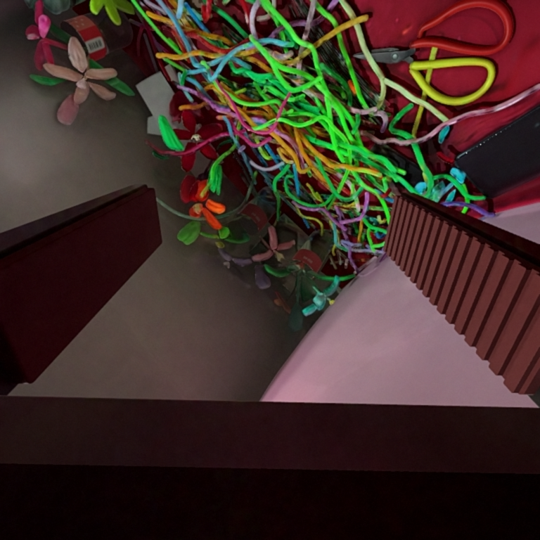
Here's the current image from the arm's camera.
1. Judging by depth only, is the red flower at 189,117 nearer to the viewer than the pink strand at 281,110? (Y/N)
N.
2. Tell me the distance between the pink strand at 281,110 and the black phone at 508,148.
I get 28.7 centimeters.
3. Which is closer to the camera if you compare the black phone at 508,148 and the point at 230,128?
The black phone at 508,148 is nearer the lens.
4. How far from the camera would you say the long green strand at 289,89 is?
39.2 centimeters from the camera.
5. Quick one: the point at 384,158 or the pale pink flower at 74,54, which is farther out from the camera?
The pale pink flower at 74,54 is the more distant one.
6. Can you tell if the point at 43,287 is more than 3 centimeters away from the camera? (Y/N)
Y.
7. Looking at this photo, what's the depth of the point at 508,157?
Close to 35.0 centimeters.
